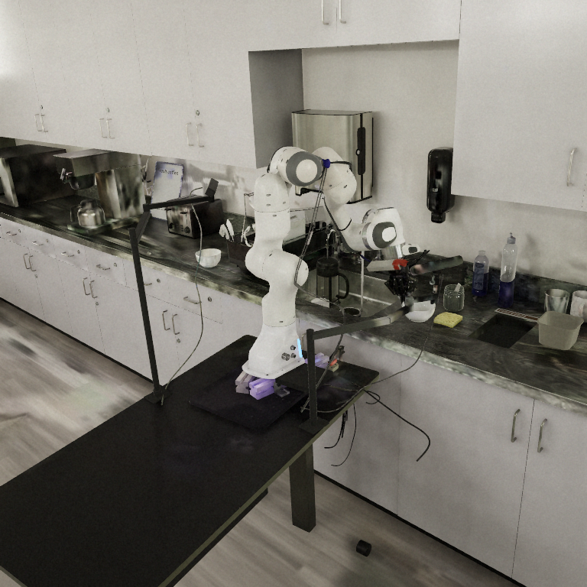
How much farther into the scene does pixel (473,274) lie than the base cabinet door at pixel (483,493) (m)? 0.35 m
Let me know the depth of the wall cupboard door at pixel (213,50). Measure in m. 2.56 m
Depth check: is the dish soap bottle at pixel (504,302) in front of pixel (210,135) from the camera's point of view? Return a boolean. True
I want the one farther from the camera, pixel (266,552) or pixel (514,423). Pixel (266,552)
1 m — is pixel (316,534) closer than that to the camera? Return a boolean. False
What distance separates pixel (431,467) from the camera (m)? 2.08 m
How far from the camera would you say pixel (472,302) is (m)? 2.28 m
